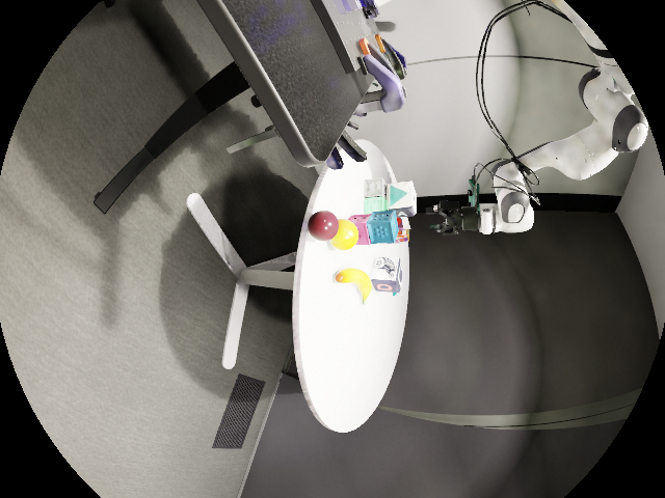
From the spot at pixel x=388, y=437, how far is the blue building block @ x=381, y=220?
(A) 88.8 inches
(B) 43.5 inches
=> B
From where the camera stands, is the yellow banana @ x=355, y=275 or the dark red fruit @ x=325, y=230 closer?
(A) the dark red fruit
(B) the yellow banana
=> A
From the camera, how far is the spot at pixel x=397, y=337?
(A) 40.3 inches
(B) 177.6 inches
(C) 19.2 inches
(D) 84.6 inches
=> A
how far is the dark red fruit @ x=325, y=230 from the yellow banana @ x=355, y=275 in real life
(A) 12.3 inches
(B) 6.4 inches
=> B
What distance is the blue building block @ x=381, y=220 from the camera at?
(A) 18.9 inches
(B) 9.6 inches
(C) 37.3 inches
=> A
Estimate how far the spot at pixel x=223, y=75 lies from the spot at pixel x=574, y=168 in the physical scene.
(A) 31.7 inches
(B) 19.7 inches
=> A
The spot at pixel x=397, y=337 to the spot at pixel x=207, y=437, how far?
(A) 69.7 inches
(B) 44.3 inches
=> B
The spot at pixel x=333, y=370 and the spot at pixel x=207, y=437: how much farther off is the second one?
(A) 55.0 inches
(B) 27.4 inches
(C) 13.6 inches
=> C
